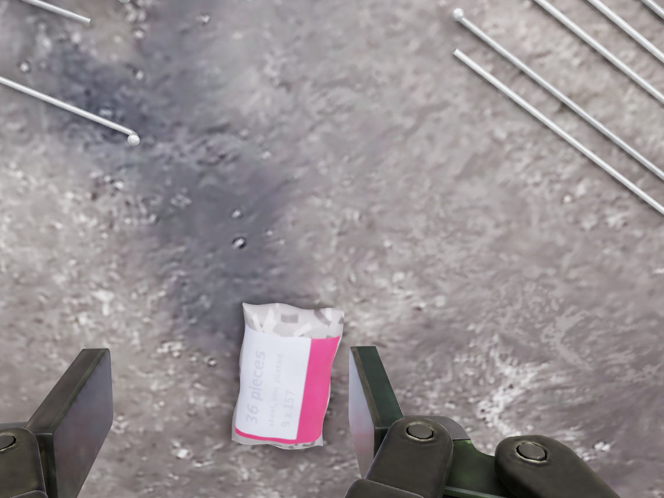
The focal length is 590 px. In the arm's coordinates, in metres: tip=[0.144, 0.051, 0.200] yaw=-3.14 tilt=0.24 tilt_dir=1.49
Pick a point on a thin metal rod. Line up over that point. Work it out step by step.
Thin metal rod: at (131, 140)
Where the gripper would land: (255, 194)
Offset right in the picture ≈ -0.050 m
Offset up in the picture ≈ 0.029 m
Picture right, in the arm's axes = (cos(yaw), sin(yaw)) = (cos(-3.14), sin(-3.14)) = (-1.000, -0.002)
Picture up, in the arm's axes = (-sin(yaw), cos(yaw)) = (0.002, -1.000)
Move = offset right × picture right + offset up × picture up = -0.050 × (-1.000, -0.002) + 0.029 × (0.002, -1.000) = (0.050, -0.029) m
Goal = tip + move = (0.144, 0.051) + (0.050, -0.029) = (0.194, 0.022) m
Distance to move = √(0.050² + (-0.029)²) = 0.058 m
Lined up before moving (within 0.02 m)? 0.058 ≥ 0.02, so no
